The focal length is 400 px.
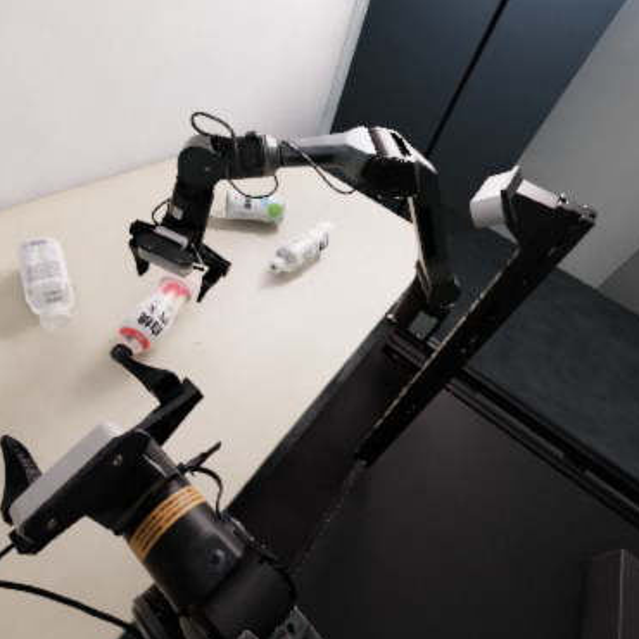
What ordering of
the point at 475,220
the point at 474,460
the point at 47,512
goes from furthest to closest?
the point at 474,460
the point at 475,220
the point at 47,512

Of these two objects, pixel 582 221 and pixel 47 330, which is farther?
pixel 47 330

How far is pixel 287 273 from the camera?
0.879 metres

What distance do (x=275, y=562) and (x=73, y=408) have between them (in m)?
0.423

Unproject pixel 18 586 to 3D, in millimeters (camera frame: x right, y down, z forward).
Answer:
(-221, 194, 310)

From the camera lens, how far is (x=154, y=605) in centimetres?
32.3

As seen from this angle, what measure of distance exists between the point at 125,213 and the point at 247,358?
45.0cm

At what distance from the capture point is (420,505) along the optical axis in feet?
2.125

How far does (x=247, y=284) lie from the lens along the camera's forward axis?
0.825 metres

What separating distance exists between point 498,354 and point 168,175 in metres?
1.747

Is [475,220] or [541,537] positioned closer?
[475,220]

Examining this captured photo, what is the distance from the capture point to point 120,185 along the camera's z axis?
0.912m

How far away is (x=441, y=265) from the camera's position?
69.6cm

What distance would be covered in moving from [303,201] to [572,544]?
0.919m

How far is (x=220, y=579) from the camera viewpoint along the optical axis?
0.920ft

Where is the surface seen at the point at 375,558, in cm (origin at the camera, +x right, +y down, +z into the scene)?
(7.7, 32.4, 58.2)

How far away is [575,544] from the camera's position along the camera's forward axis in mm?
680

